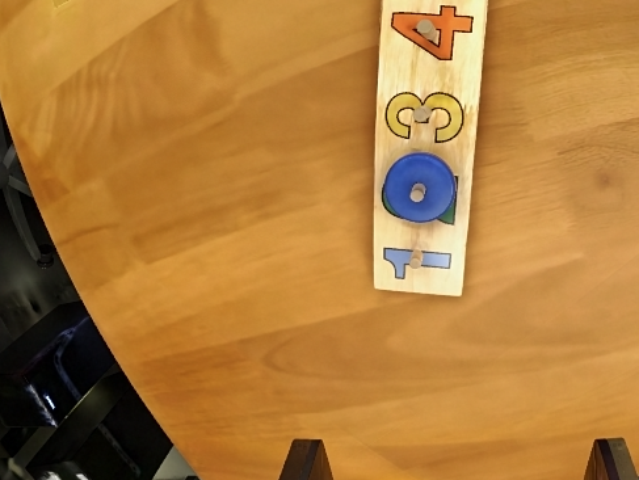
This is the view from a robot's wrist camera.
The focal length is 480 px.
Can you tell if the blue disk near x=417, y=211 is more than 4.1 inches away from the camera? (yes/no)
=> yes
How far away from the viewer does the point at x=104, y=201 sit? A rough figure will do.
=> 14 inches
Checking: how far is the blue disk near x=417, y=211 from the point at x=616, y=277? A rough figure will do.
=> 5 inches
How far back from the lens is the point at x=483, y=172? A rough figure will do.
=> 10 inches
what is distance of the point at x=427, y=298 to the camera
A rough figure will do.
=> 12 inches
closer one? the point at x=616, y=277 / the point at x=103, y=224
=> the point at x=616, y=277
